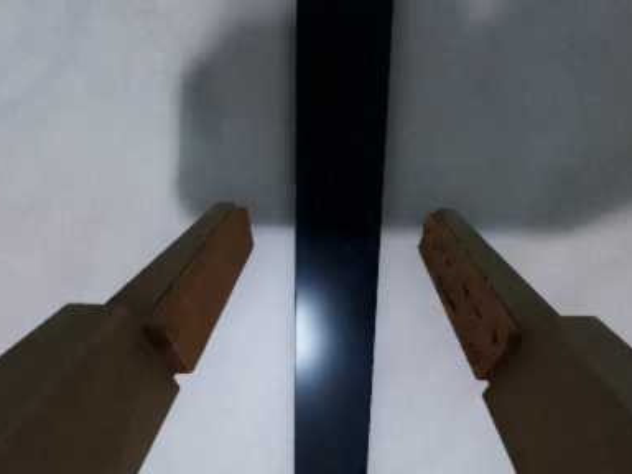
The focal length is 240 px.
i need the depth for the long black ruler at <344, 295>
(in cm) Roughly is fine. Format: JSON
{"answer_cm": 9}

How far from the camera would you say point <351, 453> is (cm)? Roughly is fine. Format: JSON
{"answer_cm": 10}

Along the viewing direction, how far away is point <223, 356> (cm)? Roughly is fine. Format: JSON
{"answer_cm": 10}

What is the depth value of point <557, 7> (cm)? Roughly is fine. Format: JSON
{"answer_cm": 7}

camera to point <88, 69> distance pls
(in cm) Roughly is fine. Format: JSON
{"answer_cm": 9}

Depth of point <404, 390> from the viewer (cm)? Roughly is fine. Format: JSON
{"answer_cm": 9}

